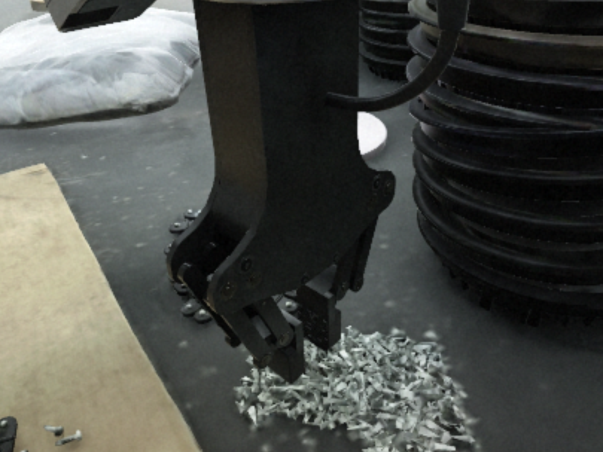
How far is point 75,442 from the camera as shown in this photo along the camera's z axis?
0.217 meters

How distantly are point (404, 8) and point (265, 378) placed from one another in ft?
1.313

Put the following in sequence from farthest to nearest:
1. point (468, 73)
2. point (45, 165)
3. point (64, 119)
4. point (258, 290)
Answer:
1. point (64, 119)
2. point (45, 165)
3. point (468, 73)
4. point (258, 290)

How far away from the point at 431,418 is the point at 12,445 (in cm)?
16.7

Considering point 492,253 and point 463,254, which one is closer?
point 492,253

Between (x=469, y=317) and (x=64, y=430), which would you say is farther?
(x=469, y=317)

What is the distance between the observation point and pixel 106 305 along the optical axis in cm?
28.0

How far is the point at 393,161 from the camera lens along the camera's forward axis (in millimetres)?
412

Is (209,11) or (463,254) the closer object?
(209,11)

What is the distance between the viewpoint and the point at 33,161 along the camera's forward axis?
44.0 centimetres

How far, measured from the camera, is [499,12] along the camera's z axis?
0.671 ft

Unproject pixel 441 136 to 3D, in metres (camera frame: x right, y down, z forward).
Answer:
(0.068, -0.044, 0.249)

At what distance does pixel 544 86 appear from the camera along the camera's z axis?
19.9cm

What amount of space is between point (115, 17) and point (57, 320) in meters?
0.154

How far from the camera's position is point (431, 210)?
268 millimetres

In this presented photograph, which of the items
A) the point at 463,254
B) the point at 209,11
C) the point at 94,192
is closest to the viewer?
the point at 209,11

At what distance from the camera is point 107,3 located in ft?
0.685

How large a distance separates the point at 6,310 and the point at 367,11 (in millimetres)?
423

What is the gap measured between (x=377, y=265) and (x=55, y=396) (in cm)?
17.5

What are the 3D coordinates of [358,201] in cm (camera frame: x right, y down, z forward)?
(2.1, -0.9, 19.0)

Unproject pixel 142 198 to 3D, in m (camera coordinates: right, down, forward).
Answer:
(-0.116, -0.021, 0.382)

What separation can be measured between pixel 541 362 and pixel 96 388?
0.201 meters

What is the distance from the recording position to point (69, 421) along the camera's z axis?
0.224 metres
